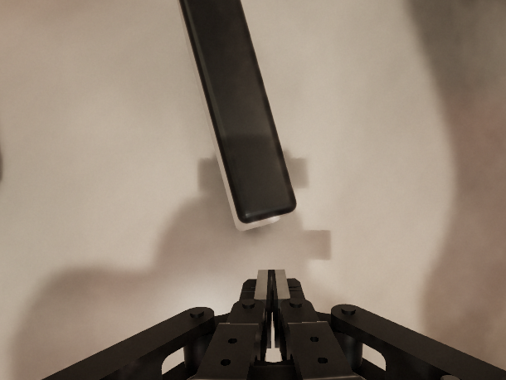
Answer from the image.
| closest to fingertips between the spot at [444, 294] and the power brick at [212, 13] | power brick |
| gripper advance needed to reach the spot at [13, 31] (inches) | 6.0 |
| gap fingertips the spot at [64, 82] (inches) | 10.5 |
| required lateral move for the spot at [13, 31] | left |
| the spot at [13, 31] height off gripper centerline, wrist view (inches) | up by 6.8 |
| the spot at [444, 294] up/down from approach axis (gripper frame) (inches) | down by 2.6 |
